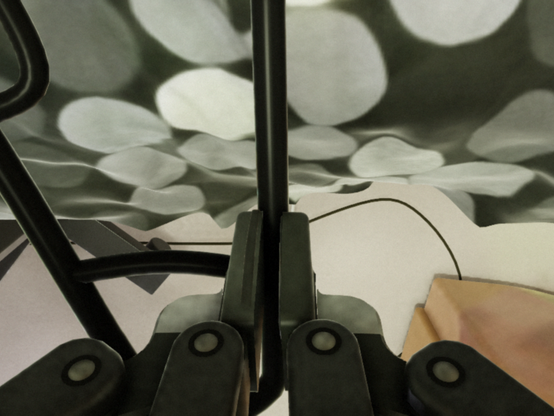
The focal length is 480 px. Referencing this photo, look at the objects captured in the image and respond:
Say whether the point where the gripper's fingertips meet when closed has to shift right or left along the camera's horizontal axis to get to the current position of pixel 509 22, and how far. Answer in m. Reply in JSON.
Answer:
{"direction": "right", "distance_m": 0.152}

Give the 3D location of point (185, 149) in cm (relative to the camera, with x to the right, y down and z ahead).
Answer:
(-7.9, -5.0, 41.6)

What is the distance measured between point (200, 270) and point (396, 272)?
118.7 cm

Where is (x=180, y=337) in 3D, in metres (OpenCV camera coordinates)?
(-0.016, 0.021, 0.080)

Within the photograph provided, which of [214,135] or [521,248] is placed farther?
[521,248]

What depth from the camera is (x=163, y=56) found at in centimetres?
31.9

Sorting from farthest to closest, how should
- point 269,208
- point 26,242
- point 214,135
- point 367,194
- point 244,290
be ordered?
1. point 367,194
2. point 26,242
3. point 214,135
4. point 269,208
5. point 244,290

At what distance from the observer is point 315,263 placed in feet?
4.056

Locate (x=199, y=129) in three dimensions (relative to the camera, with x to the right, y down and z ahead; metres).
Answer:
(-0.062, -0.063, 0.388)

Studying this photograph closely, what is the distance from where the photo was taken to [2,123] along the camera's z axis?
0.369 metres

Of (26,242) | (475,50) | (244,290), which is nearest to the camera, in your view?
(244,290)

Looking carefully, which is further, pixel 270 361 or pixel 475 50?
pixel 475 50

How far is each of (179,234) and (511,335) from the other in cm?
78.6

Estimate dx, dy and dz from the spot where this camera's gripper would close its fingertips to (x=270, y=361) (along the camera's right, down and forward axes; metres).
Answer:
(-0.001, 0.032, 0.004)

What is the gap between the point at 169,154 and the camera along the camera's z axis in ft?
1.431

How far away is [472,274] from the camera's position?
125.4 centimetres

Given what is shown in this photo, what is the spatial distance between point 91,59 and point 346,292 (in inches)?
41.04

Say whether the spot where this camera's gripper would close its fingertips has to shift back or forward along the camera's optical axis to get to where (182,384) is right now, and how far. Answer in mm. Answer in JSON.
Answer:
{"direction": "back", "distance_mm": 51}

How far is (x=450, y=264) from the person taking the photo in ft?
4.074

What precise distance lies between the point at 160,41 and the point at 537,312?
111.4cm

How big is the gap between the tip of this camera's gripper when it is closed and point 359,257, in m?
1.135

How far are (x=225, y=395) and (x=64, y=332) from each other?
1387mm

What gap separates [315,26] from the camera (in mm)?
303

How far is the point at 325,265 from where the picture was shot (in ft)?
4.064

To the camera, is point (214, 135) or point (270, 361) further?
point (214, 135)

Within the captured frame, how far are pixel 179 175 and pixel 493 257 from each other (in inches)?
39.96

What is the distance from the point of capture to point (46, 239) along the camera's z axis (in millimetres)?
117
